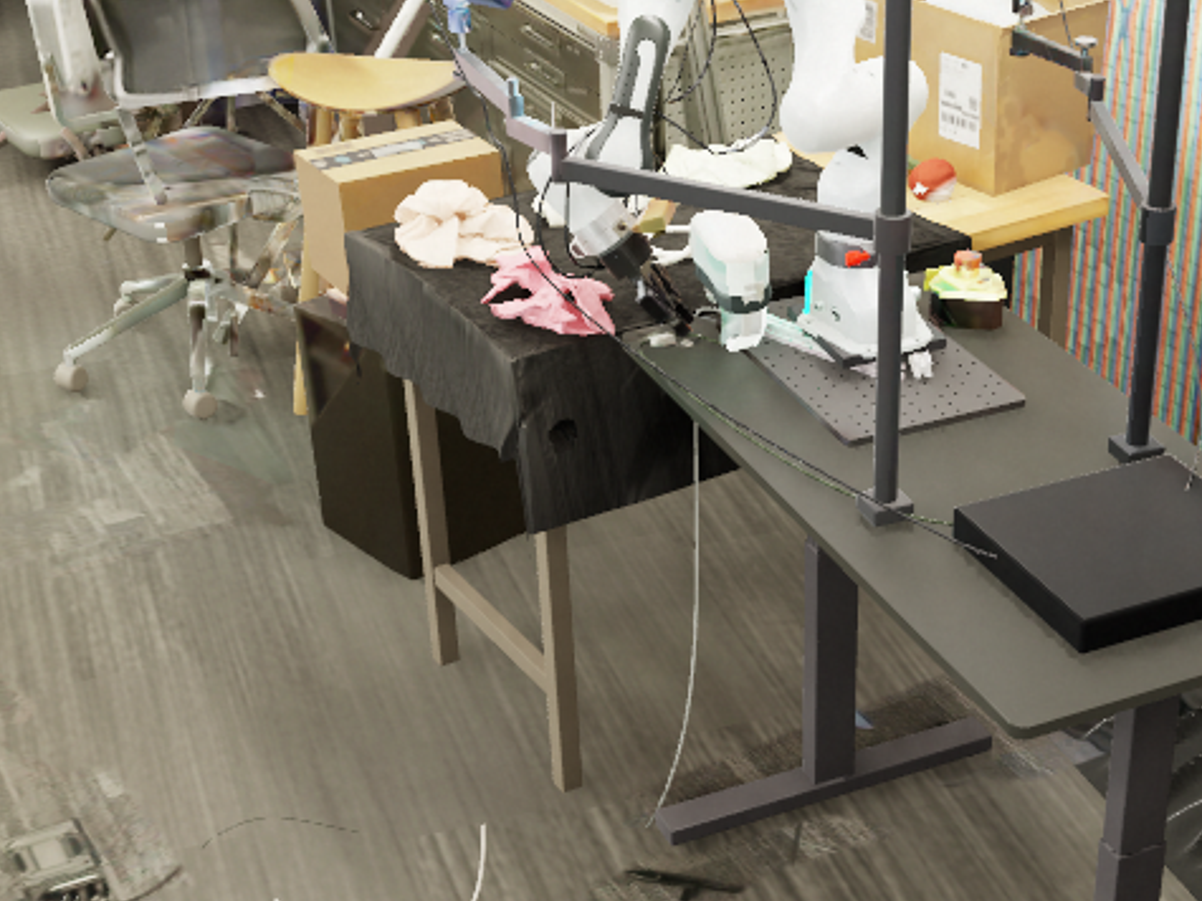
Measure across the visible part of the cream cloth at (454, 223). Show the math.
Actual size: about 21.1 cm
Endpoints: (402, 223), (528, 223)
Size in the image = 528 - 402 = 126 px
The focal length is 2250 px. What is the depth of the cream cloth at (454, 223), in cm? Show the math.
Distance from the camera = focal length * actual size / size in the image = 2250 * 21.1 / 126 = 376.8 cm
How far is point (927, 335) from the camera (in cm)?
338.8
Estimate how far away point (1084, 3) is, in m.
4.064
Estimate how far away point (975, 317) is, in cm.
354.2
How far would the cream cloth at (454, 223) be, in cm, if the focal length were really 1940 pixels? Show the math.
Distance from the camera = focal length * actual size / size in the image = 1940 * 21.1 / 126 = 324.9 cm
